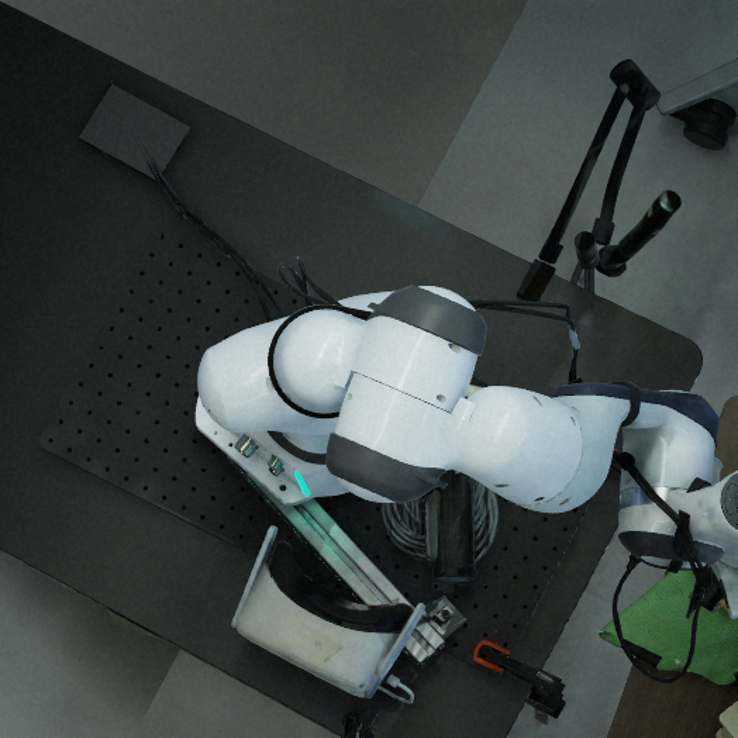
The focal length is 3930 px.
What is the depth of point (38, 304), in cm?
462.0
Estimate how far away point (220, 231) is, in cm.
462.7
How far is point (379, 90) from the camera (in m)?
5.434
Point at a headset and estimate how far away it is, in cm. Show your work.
Pixel: (262, 617)
Endpoints: (249, 577), (398, 655)
Apparent span = √((398 − 249)² + (655 − 577)²) = 168 px
Actual span ≈ 19.0 cm
Depth = focal length × actual span / apparent span = 3930 × 19.0 / 168 = 444.5 cm
